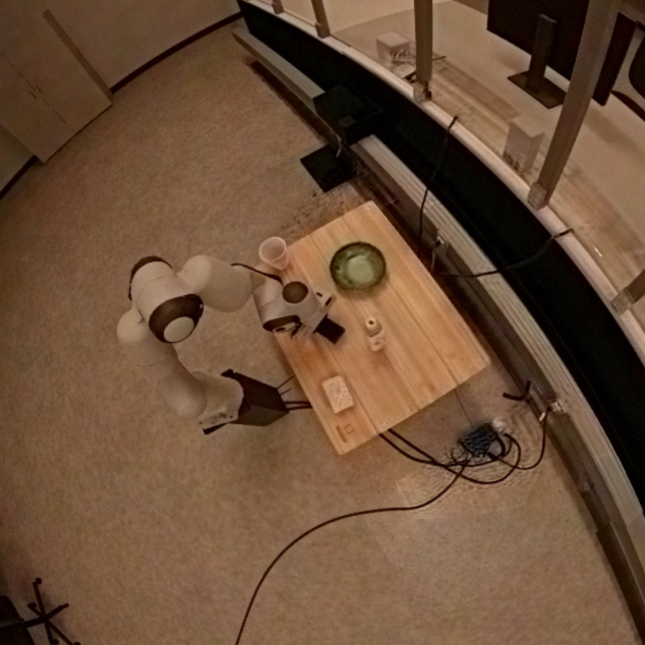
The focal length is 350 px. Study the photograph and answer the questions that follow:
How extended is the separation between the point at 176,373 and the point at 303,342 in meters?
0.430

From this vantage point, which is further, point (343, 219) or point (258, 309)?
point (343, 219)

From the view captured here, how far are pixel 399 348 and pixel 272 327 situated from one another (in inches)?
17.58

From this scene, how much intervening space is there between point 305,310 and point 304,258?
43.2 centimetres

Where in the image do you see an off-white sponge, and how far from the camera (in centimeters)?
(341, 392), 113.9 centimeters

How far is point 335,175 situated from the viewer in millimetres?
1972

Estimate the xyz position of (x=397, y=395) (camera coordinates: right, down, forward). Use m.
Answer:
(0.245, 0.240, 1.120)

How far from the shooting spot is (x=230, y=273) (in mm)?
752

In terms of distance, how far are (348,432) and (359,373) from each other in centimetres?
20.2

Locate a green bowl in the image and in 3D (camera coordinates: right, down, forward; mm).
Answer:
(353, 260), at (115, -230, 1293)

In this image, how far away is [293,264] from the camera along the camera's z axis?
4.454 feet

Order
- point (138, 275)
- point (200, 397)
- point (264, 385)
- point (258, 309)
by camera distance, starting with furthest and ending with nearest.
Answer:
point (264, 385), point (258, 309), point (200, 397), point (138, 275)

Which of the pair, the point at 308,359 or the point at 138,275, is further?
the point at 308,359

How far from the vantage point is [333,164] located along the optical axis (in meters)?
2.005

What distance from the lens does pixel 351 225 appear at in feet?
4.450

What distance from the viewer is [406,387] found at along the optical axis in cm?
112.1

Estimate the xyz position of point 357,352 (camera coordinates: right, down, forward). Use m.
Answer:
(0.120, 0.103, 1.194)

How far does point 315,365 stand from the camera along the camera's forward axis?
1.212 m

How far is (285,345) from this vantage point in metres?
1.260

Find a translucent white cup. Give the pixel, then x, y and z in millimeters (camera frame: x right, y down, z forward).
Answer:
[274,251], at (-189, -274, 1339)
